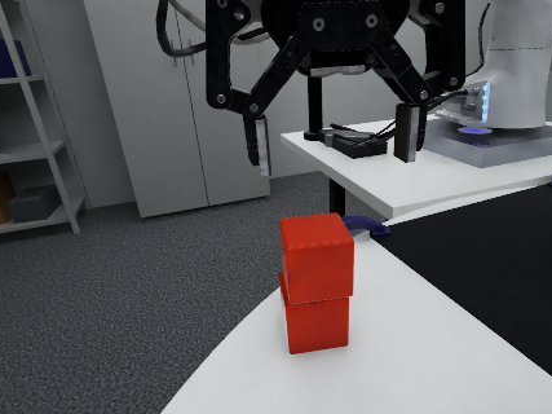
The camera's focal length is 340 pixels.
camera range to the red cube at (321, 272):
24.5 cm.
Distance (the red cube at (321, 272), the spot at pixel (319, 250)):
1.8 cm.
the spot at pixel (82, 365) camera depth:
128.2 cm.
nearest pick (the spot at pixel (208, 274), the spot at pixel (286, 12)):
The spot at pixel (286, 12).
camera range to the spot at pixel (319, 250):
23.7 cm.
